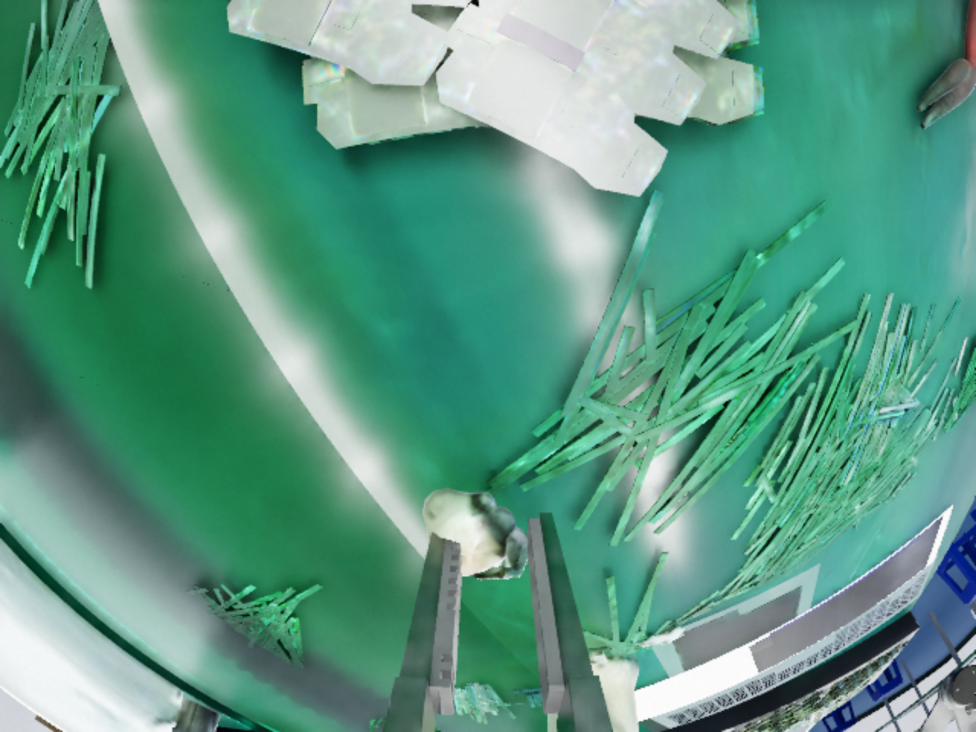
Question: In which direction and by how much should the end effector translate sideways to align with the dark sheet seen at (761, 613) (inches)? Reply in plain English.
Answer: The off-center distance of the dark sheet seen at (761, 613) from the gripper centerline is 7.3 in to the right.

Question: In which direction and by how much should the end effector translate sideways to align with the black white sheet seen at (671, 697) (inches)? Reply in plain English.
Answer: The off-center distance of the black white sheet seen at (671, 697) from the gripper centerline is 6.4 in to the right.

Question: From the gripper's perspective, how far above or below its aim is the black white sheet seen at (671, 697) (inches)? Reply in plain English.
Answer: The vertical component of the black white sheet seen at (671, 697)'s offset from the gripper axis, in the wrist image, is 11.7 in down.

